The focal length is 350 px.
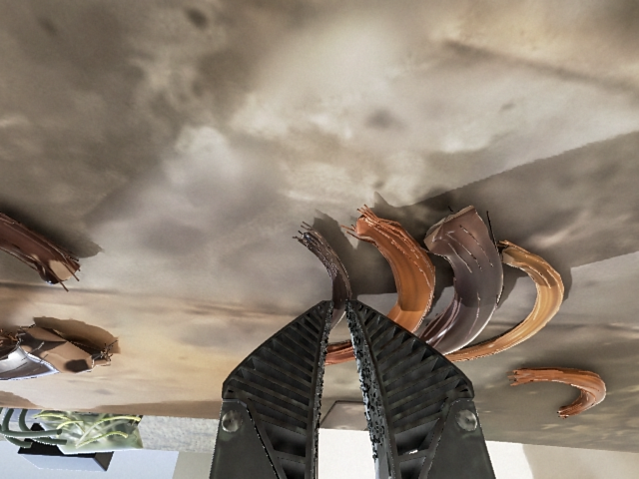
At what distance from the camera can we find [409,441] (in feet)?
0.31

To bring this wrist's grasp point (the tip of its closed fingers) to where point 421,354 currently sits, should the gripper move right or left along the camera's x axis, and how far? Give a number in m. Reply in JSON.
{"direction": "right", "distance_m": 0.024}

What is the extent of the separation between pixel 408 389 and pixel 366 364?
0.01m

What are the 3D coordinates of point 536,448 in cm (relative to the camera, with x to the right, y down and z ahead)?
(38.8, 37.4, 61.8)

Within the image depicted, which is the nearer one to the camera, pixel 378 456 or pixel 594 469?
pixel 378 456

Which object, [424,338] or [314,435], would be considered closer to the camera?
[314,435]

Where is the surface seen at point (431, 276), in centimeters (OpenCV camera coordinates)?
(4.0, 1.3, 12.2)

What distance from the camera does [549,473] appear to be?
0.58m

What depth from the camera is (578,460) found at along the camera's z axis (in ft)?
1.77

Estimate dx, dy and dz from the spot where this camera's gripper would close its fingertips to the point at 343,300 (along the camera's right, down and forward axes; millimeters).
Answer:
(2, 2, 0)

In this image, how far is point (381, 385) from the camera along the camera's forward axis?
0.309 ft

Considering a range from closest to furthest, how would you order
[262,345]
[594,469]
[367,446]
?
[262,345]
[594,469]
[367,446]

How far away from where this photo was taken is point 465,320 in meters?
0.14

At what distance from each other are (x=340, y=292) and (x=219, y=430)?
0.06 m

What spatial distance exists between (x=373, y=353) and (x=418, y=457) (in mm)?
29

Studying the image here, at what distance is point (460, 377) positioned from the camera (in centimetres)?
9.6

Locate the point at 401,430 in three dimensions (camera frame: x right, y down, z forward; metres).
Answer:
(0.020, 0.047, 0.086)

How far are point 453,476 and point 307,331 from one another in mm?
54

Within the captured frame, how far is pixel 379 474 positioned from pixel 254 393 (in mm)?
40

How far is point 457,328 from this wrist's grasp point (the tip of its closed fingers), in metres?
0.05

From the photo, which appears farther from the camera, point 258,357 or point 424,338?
point 424,338

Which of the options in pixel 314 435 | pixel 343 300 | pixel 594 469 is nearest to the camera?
pixel 314 435

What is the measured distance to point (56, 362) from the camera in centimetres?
15.3

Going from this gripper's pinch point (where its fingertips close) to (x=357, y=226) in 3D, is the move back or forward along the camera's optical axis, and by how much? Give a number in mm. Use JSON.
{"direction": "back", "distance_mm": 26}

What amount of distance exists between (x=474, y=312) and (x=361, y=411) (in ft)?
0.42

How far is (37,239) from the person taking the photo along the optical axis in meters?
0.11

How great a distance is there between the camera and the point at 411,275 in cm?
11.9
